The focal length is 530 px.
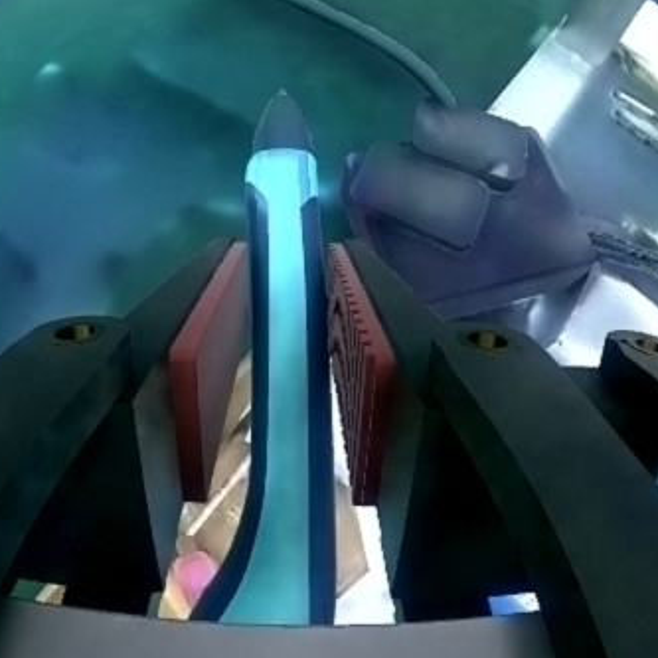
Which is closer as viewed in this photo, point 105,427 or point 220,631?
point 220,631

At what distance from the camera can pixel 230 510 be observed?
212 mm

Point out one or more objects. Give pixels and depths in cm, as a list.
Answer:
- light blue pen (291, 291): 11.9 cm

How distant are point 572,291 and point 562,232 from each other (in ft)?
0.109

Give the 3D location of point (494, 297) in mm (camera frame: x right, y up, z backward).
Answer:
(75, 15, -231)

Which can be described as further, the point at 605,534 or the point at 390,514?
the point at 390,514

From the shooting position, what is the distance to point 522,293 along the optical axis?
0.239 meters

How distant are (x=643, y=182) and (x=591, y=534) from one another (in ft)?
1.113

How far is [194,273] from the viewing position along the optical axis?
8.6 centimetres

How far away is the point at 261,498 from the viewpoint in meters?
0.104

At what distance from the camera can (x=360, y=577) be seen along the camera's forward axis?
0.211m

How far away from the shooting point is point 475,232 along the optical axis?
21.8 centimetres

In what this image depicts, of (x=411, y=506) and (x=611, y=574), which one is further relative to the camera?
(x=411, y=506)

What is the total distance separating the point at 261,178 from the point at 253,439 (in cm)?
6.5

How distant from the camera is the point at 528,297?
251mm

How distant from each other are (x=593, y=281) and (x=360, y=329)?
0.209m

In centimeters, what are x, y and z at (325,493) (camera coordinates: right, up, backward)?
(-0.1, -3.4, -10.7)

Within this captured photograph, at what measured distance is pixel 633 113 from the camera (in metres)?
0.303
